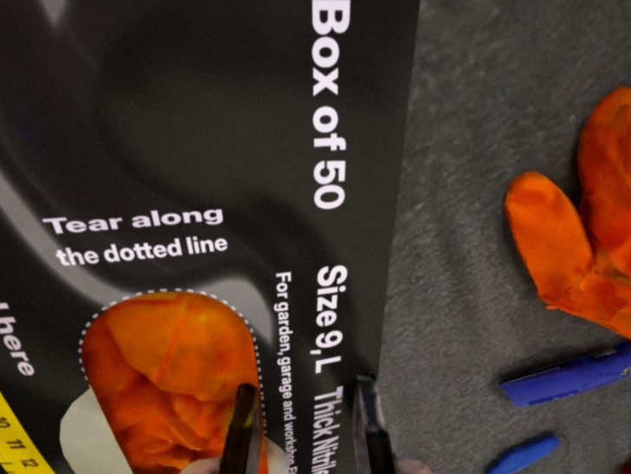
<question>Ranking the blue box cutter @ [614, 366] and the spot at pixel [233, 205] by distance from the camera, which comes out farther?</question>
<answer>The blue box cutter @ [614, 366] is the farther one.</answer>
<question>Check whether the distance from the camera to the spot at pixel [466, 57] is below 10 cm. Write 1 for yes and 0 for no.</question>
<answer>0</answer>
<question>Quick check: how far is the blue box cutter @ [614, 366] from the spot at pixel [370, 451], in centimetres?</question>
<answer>Straight line: 21.9 cm.</answer>
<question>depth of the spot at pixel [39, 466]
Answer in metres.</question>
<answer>0.105 m.</answer>
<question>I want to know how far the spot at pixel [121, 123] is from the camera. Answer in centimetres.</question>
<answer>The depth is 6.7 cm.</answer>
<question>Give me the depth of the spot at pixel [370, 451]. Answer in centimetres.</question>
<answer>It's 9.1 cm away.</answer>
